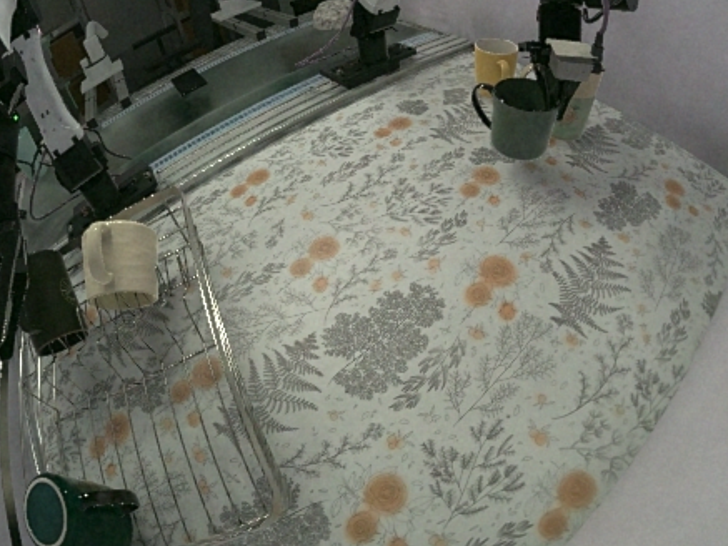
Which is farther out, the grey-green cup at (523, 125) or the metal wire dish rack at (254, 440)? The grey-green cup.
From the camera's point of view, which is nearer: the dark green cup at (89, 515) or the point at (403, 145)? The dark green cup at (89, 515).
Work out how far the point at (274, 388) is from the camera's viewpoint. About 403 mm.
